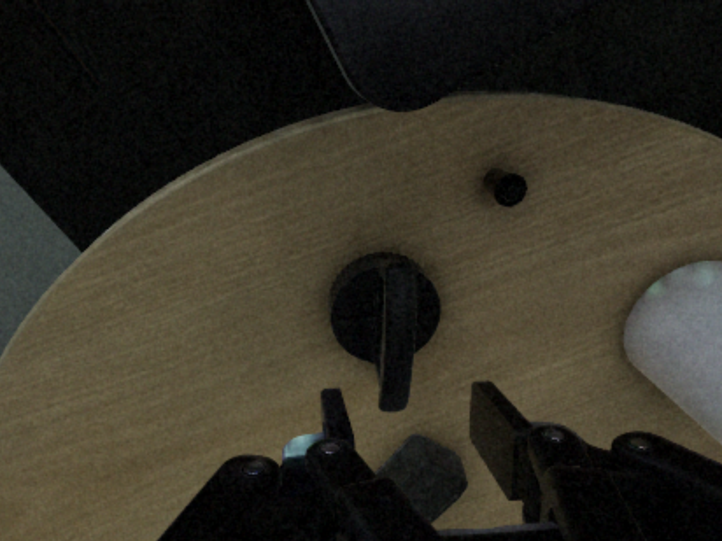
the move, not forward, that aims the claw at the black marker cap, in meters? right 0.076, then up 0.069
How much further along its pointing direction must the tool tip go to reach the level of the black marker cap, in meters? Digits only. 0.114
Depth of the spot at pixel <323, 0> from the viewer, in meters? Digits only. 0.146
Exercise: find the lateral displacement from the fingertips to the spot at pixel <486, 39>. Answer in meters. right 0.023
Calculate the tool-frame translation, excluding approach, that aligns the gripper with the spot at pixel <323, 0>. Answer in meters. left 0.027, then up 0.126
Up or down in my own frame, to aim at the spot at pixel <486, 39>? up
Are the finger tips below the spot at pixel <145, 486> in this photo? no
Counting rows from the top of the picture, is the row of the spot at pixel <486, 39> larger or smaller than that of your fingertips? smaller
